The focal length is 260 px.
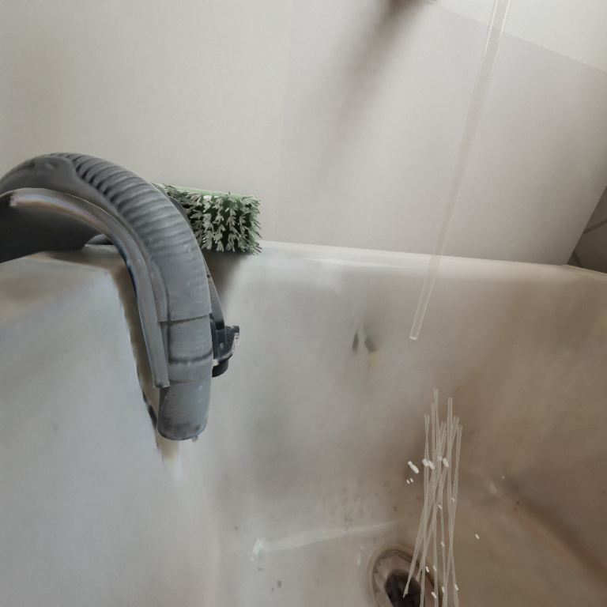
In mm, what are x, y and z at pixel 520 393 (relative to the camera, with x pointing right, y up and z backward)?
(290, -120, -348)

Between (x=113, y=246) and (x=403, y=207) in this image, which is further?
(x=403, y=207)

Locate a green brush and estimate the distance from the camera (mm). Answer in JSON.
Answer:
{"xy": [227, 228], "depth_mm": 195}

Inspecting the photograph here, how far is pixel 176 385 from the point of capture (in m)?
0.130

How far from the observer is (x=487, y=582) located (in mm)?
275

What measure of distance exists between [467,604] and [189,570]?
0.284m

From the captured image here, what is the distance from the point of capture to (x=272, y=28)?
0.198 m

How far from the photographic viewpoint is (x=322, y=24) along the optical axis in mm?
204

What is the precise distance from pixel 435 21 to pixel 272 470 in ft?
1.473

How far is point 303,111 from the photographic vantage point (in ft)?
0.733

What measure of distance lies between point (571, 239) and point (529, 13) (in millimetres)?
265

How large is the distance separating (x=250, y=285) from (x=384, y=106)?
20.3 cm

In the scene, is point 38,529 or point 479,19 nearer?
point 38,529

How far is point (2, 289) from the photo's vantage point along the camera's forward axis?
9.1 cm

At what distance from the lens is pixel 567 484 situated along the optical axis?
12.17 inches

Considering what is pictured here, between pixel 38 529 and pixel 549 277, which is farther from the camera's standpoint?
pixel 549 277

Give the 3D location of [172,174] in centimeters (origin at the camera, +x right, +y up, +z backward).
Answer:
(-11.0, 10.8, -21.9)

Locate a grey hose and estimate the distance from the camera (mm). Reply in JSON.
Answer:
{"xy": [31, 219], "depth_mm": 119}

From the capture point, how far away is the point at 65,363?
0.278 feet
